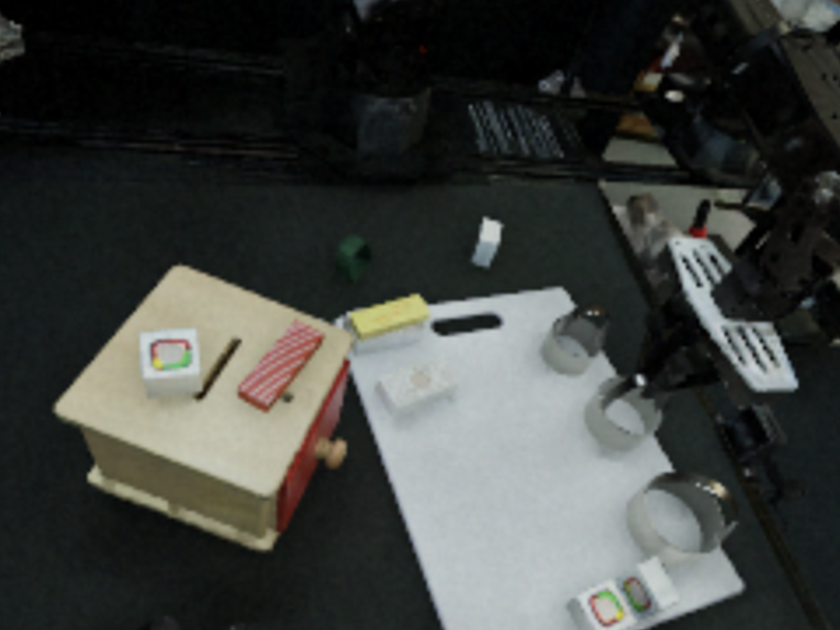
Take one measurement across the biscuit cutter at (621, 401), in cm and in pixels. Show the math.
Actual span ~ 7.0 cm
Edges: (602, 382), (654, 433)
Apparent span = sqrt((654 - 602)**2 + (433 - 382)**2) = 73 px
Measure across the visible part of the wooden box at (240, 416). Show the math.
Actual span ~ 18.2 cm
Edges: (94, 358), (342, 457)
Apparent span = sqrt((342 - 94)**2 + (457 - 358)**2) = 267 px
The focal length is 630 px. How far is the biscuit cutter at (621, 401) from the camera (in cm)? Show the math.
Distance from the camera = focal length * actual span / apparent span = 630 * 7.0 / 73 = 60.4 cm
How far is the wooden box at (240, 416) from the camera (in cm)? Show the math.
Distance from the camera = focal length * actual span / apparent span = 630 * 18.2 / 267 = 42.9 cm
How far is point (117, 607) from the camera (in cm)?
44.1
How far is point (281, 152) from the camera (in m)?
0.742
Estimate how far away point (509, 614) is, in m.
0.493
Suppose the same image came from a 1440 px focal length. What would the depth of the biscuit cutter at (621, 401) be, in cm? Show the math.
Distance from the camera = focal length * actual span / apparent span = 1440 * 7.0 / 73 = 138.1 cm
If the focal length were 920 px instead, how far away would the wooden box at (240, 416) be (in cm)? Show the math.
Distance from the camera = focal length * actual span / apparent span = 920 * 18.2 / 267 = 62.7 cm
